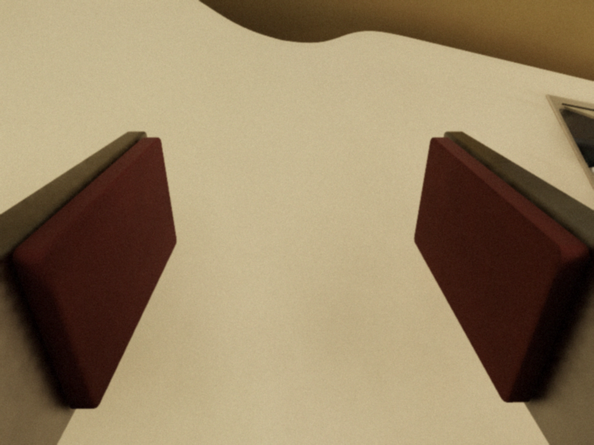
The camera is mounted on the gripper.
The camera sees the surface at (x=158, y=173) at a depth of 2.9 inches.
From where the picture was taken, the surface at (x=119, y=155) is about 2.5 inches away.
Of the surface at (x=148, y=250) and the surface at (x=529, y=346), the one in front from the camera's view is the surface at (x=529, y=346).
The surface at (x=496, y=330) sits 2.1 inches from the camera.
Measured from the camera, the surface at (x=138, y=195) is 2.5 inches away.
In camera coordinates, the surface at (x=489, y=322) has a depth of 2.1 inches.
The direct distance between the surface at (x=158, y=173) and the surface at (x=148, y=250) works out to 0.6 inches.
